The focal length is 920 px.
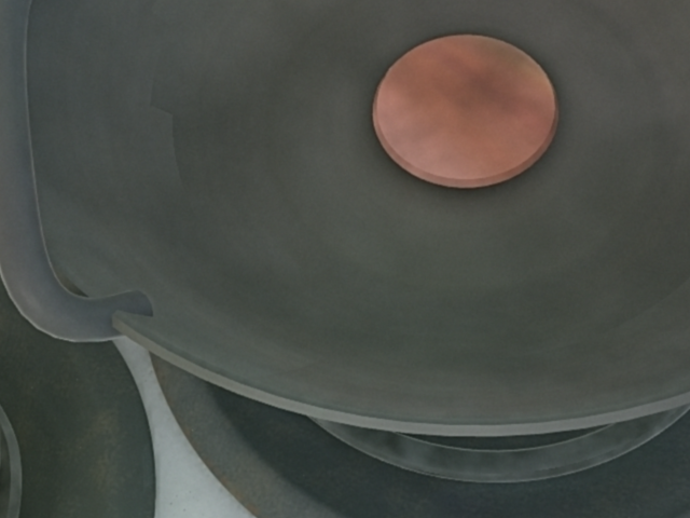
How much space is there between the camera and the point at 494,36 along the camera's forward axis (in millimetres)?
323

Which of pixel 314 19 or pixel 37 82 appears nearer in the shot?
pixel 37 82

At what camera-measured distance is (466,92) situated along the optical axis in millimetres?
305

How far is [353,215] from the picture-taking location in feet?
0.967

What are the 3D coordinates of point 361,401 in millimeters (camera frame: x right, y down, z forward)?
(4, 30, 193)

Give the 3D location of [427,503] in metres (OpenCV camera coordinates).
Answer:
(0.025, 0.073, 0.272)

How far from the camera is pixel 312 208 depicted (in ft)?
0.975

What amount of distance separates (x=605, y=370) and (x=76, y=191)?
0.469 feet

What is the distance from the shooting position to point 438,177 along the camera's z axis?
0.957 feet

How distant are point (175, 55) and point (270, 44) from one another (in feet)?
0.117

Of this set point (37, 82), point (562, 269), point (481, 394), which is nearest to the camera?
point (481, 394)

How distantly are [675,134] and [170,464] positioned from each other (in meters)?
0.192

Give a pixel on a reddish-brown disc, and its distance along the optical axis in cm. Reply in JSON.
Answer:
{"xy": [469, 138], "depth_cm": 29.7}

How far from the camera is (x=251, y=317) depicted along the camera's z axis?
0.250 m

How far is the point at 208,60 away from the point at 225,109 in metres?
0.018

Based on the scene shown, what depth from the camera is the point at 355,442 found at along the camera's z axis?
0.265m

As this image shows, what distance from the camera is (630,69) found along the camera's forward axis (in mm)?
311

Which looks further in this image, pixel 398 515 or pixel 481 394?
pixel 398 515
